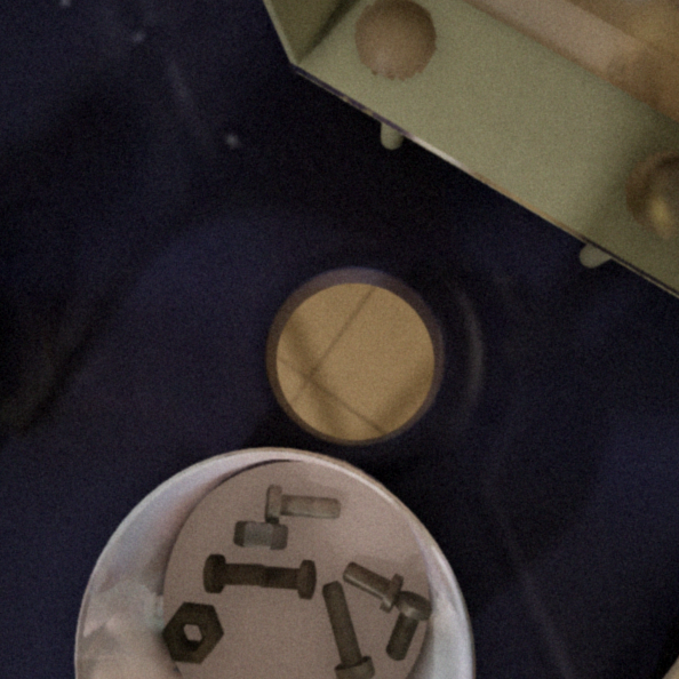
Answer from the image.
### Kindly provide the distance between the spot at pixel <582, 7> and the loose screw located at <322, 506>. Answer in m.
0.104 metres.

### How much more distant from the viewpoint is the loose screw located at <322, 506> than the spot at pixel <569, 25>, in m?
0.037 metres.

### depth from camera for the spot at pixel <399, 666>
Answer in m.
0.157 metres.

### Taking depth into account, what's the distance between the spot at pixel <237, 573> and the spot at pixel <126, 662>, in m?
0.026 metres.

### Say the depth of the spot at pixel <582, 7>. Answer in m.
0.118 metres.

